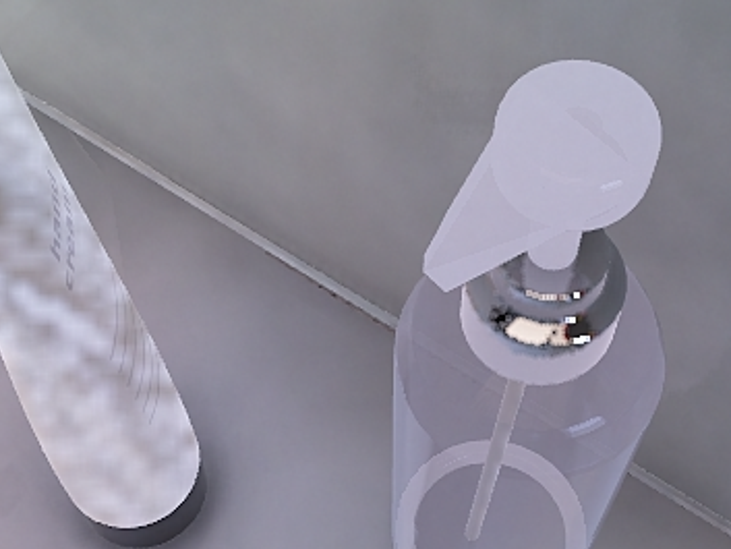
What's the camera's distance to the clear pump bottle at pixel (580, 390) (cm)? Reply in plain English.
The camera is separated from the clear pump bottle at pixel (580, 390) by 25.1 cm.
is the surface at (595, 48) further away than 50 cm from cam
no
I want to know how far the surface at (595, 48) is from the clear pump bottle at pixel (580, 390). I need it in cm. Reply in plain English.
The distance of the surface at (595, 48) from the clear pump bottle at pixel (580, 390) is about 6.6 cm.
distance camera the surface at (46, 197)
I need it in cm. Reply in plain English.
The surface at (46, 197) has a depth from the camera of 25.3 cm.
